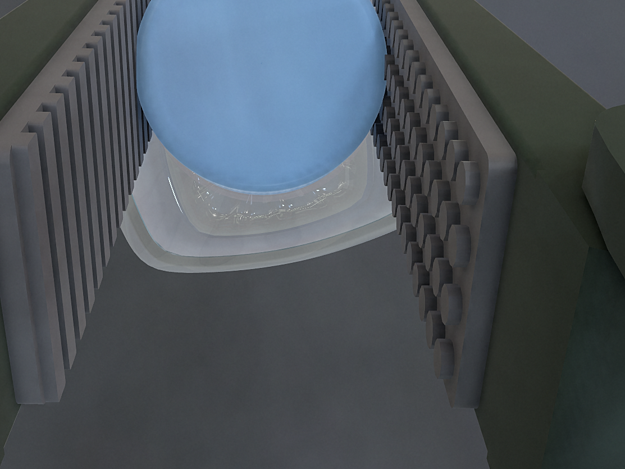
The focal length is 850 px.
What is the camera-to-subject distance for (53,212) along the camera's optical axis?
64mm

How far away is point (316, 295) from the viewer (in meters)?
0.303

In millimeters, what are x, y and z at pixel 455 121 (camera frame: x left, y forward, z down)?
(-11, 68, -9)

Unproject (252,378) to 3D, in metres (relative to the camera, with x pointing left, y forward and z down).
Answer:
(0.021, 0.304, 0.051)

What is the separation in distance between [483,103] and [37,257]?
3.6 cm

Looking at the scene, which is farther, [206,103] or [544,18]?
[544,18]

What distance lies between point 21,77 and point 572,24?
0.270 meters

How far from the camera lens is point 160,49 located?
10.1 cm

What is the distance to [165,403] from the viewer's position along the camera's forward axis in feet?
0.993

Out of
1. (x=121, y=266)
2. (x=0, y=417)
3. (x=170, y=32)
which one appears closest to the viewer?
(x=0, y=417)

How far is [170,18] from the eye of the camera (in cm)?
10.1

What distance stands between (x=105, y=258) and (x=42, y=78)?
0.022 meters

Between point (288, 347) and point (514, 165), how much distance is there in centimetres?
25.1

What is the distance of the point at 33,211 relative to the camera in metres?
0.059

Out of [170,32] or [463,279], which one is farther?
[170,32]

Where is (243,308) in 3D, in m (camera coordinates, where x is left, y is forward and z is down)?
(0.024, 0.302, 0.026)

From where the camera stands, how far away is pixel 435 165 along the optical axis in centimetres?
7.3

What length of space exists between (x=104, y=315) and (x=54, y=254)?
0.243m

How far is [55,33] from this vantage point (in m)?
0.077

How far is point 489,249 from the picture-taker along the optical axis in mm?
61

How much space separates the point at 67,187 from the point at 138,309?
0.782 feet

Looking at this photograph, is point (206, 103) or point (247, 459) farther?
point (247, 459)

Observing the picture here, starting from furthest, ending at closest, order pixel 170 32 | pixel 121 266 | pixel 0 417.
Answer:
pixel 121 266
pixel 170 32
pixel 0 417
